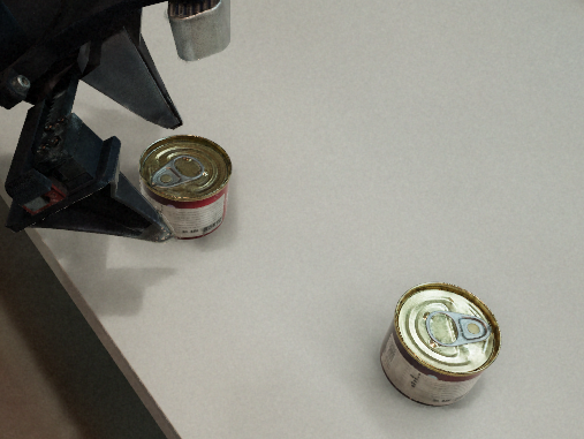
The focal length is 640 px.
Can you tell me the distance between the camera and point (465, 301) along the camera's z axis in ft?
1.11

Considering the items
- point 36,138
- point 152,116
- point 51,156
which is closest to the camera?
point 51,156

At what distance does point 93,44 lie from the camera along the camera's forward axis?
0.30 m

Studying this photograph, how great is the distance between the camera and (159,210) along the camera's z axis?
1.213 feet

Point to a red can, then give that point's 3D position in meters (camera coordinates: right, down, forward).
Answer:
(194,186), at (-0.057, -0.019, 0.370)

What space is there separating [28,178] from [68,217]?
59 mm

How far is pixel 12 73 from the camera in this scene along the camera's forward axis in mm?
276

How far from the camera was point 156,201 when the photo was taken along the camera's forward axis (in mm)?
366

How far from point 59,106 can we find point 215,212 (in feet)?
0.40

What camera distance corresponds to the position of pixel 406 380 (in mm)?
326

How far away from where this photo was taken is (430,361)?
312mm

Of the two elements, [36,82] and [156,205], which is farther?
[156,205]

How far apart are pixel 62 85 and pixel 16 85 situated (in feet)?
0.08

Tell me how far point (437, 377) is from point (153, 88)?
23.0 centimetres

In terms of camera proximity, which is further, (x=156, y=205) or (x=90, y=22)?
(x=156, y=205)

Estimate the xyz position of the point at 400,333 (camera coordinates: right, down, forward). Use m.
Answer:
(0.053, 0.056, 0.316)

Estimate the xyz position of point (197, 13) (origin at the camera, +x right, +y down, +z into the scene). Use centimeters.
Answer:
(-3.8, -8.3, 26.0)

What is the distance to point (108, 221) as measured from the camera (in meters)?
0.33
